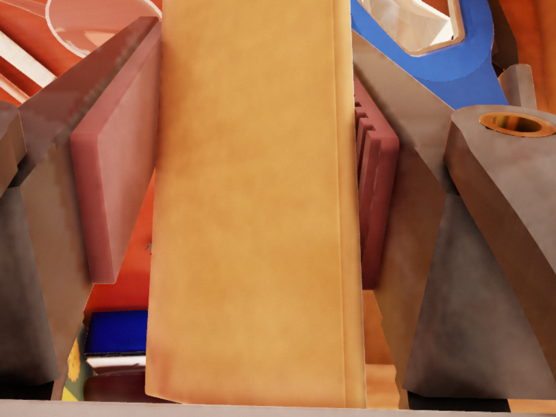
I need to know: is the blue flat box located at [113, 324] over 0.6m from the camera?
no
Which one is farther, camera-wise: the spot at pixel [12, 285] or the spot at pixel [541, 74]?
the spot at pixel [541, 74]
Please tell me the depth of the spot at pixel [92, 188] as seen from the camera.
0.059m
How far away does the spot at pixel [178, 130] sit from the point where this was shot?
0.093m
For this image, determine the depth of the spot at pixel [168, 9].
0.102m
